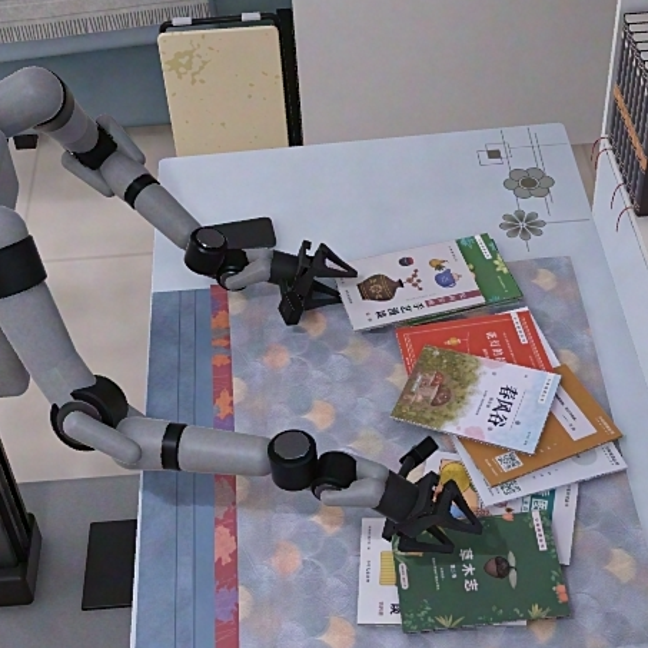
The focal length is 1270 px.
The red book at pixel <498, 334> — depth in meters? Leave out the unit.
2.10
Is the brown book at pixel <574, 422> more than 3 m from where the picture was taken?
No
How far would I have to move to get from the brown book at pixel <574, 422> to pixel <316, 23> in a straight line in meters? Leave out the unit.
1.72
